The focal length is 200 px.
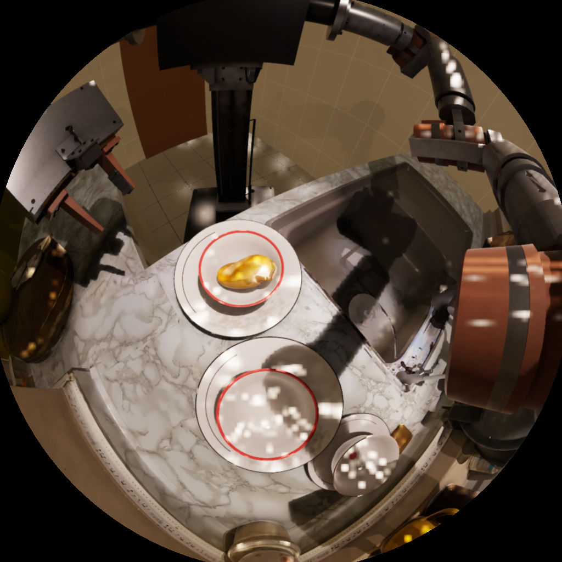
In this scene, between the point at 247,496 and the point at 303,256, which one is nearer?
the point at 247,496

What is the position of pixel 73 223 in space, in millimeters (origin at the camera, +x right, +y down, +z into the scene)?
(-545, -152, 308)

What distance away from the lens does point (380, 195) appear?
0.555 metres

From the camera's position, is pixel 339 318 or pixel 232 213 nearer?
pixel 339 318

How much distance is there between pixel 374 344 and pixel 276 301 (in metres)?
0.319

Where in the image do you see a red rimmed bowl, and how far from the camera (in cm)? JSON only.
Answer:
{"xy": [268, 432], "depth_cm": 21.9}

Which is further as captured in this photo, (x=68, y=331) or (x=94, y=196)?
(x=94, y=196)

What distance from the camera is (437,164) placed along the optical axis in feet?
0.654

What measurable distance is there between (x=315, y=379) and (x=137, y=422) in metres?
0.292

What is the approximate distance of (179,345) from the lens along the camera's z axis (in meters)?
0.266

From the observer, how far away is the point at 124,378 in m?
0.225

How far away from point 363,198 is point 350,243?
0.156m

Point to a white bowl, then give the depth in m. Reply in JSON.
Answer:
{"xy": [362, 456], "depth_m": 0.219}

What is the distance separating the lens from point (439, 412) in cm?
23.5

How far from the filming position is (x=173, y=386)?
0.239 meters

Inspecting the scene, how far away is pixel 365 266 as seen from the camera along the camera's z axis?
22.12 inches

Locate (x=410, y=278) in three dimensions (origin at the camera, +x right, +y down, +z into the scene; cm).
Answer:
(43.1, -0.8, 57.0)

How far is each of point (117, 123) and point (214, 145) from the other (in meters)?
0.627

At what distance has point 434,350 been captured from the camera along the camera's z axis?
1.063 feet
